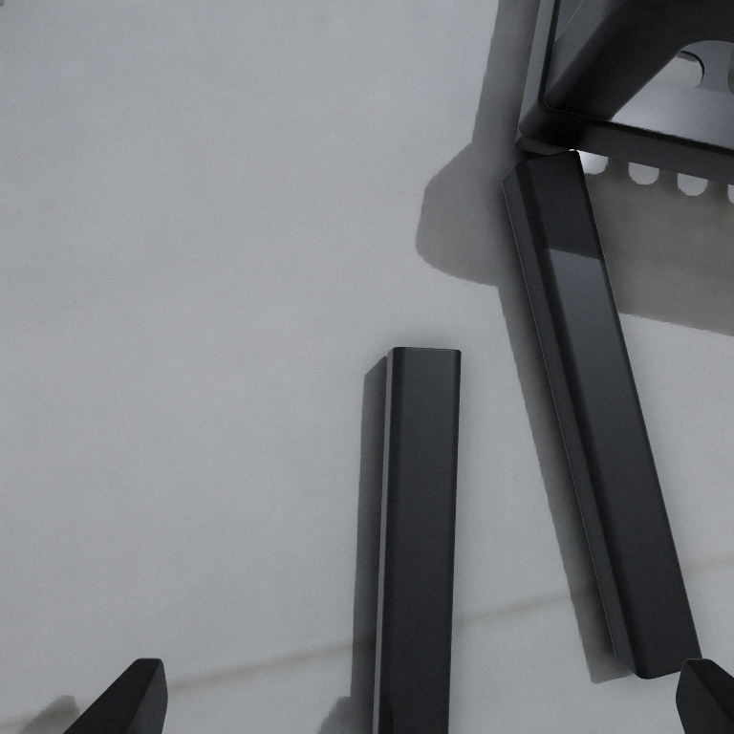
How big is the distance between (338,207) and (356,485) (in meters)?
0.10

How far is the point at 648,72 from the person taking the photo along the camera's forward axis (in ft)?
0.59

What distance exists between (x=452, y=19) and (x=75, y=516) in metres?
0.22

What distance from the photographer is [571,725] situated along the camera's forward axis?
239 mm

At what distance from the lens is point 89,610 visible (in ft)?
0.75

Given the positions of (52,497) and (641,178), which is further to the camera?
(641,178)

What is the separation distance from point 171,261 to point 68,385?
0.05 metres

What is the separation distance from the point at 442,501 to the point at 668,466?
0.09 metres

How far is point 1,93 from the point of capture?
235mm

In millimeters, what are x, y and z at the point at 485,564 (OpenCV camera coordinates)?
(41, 68, 239)

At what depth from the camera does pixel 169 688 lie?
0.752 ft

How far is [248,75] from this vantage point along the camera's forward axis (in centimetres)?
24.2

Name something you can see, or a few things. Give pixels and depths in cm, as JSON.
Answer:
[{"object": "black bar", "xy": [412, 678], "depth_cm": 21.3}]

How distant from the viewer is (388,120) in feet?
0.80

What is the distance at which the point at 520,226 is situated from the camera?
0.23m

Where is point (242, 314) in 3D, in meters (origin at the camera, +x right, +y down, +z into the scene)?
(-0.043, -0.018, 0.238)
